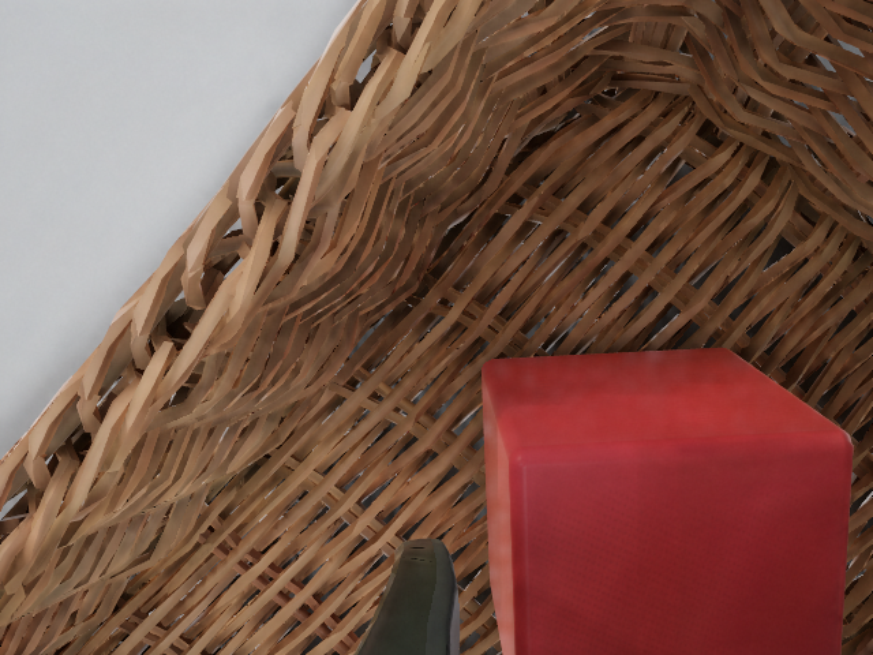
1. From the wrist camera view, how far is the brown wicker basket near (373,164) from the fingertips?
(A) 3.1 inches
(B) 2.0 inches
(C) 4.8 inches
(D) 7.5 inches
(A)
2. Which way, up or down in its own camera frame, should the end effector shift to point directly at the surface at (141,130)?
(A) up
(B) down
(A)
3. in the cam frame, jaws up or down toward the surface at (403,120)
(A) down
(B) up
(B)
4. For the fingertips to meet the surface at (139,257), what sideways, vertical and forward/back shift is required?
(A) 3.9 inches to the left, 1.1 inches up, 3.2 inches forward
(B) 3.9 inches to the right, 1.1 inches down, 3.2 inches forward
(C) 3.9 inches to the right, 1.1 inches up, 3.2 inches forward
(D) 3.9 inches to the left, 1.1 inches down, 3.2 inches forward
(A)
